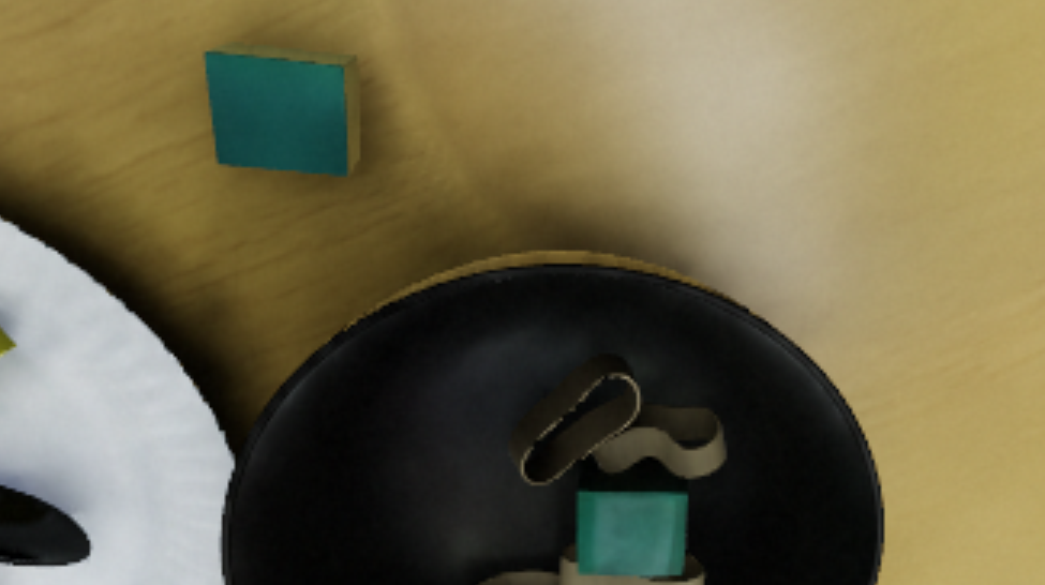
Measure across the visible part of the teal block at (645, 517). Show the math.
Actual size: about 3.5 cm
Edge pixels: (575, 517), (688, 517)
Apparent size = 688 - 575 = 113 px
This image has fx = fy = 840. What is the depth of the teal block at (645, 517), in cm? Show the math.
Distance = focal length * actual size / apparent size = 840 * 3.5 / 113 = 26.0 cm
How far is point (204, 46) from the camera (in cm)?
21.8
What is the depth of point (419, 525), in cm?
27.6
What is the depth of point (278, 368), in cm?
25.8
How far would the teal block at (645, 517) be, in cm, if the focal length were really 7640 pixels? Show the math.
Distance = focal length * actual size / apparent size = 7640 * 3.5 / 113 = 236.6 cm
